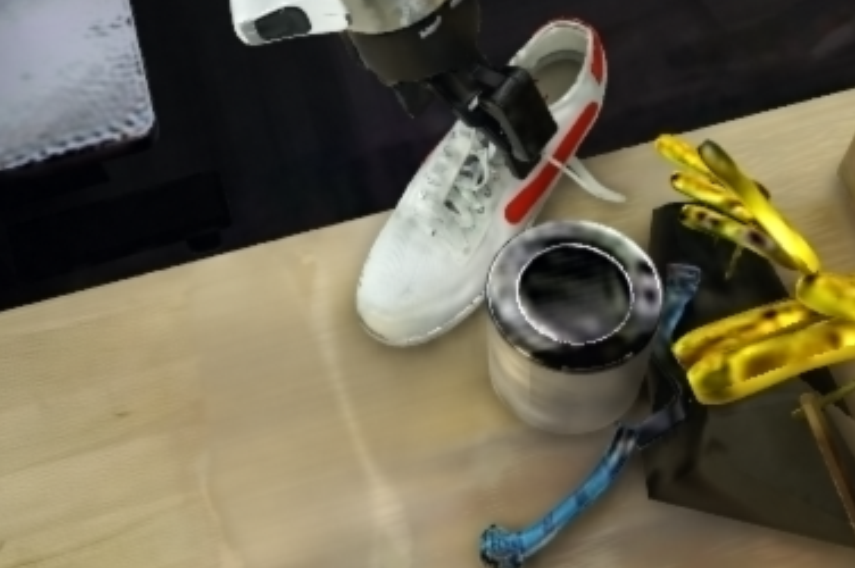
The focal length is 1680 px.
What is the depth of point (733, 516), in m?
1.050
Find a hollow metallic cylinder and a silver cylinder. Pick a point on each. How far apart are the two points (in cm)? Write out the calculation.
Hollow metallic cylinder: pixel (610, 303), depth ≈ 94.3 cm
Silver cylinder: pixel (565, 407), depth ≈ 100.3 cm
Gap in the image plane ≈ 7.1 cm
Depth gap = 100.3 - 94.3 = 6.0 cm
Straight-line distance = sqrt(gap in the image plane^2 + depth gap^2) = sqrt(7.1^2 + 6.0^2) = 9.3 cm
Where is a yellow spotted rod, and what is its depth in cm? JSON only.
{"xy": [812, 341], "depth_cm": 88.9}
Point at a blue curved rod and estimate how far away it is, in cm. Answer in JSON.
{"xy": [496, 560], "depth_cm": 102.3}
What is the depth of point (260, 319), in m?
1.095
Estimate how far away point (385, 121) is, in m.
2.083
